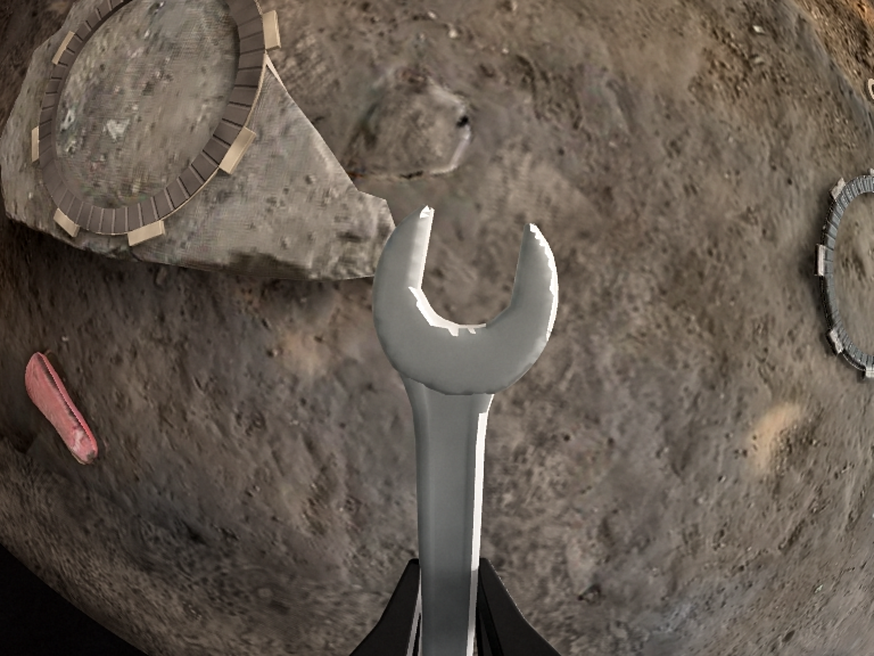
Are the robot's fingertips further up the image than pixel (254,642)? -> Yes.
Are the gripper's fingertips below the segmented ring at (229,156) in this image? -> Yes.
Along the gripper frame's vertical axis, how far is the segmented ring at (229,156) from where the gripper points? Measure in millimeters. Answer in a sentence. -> Looking through the wrist camera, the vertical separation between the gripper's forward line and the segmented ring at (229,156) is 118mm up.
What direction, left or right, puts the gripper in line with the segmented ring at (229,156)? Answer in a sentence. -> The lateral correction needed for the segmented ring at (229,156) is to the left.
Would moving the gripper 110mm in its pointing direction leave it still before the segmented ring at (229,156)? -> No
